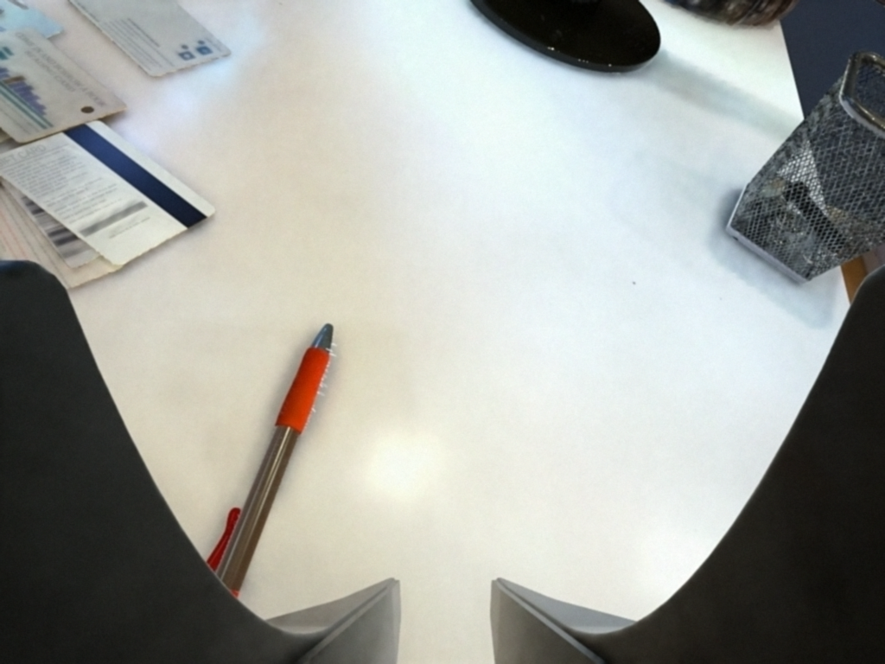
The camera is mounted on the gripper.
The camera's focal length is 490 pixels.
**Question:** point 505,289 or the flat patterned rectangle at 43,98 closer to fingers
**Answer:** That's point 505,289.

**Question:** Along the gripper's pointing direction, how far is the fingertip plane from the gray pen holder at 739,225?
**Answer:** Approx. 0.29 m.

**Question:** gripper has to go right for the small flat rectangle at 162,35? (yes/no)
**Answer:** no

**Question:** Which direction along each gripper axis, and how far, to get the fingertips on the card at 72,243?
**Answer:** Measured from the fingertips in the gripper's own frame, the card at 72,243 lies 0.17 m to the left, 0.06 m up and 0.13 m forward.

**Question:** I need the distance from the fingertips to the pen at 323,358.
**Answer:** Around 0.13 m to the pen at 323,358.

